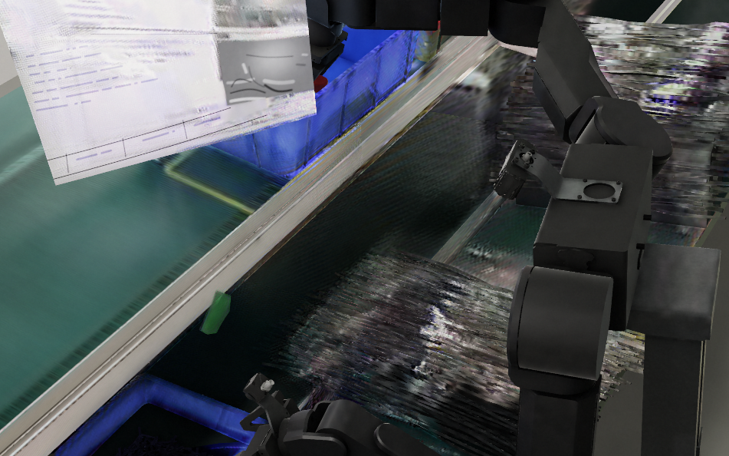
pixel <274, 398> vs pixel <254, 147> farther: pixel <254, 147>
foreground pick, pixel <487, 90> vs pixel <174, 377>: pixel <174, 377>
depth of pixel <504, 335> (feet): 7.1
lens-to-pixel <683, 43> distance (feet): 9.0
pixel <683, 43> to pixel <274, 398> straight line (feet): 5.0
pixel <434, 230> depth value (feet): 8.6
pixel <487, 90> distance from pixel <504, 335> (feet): 3.7
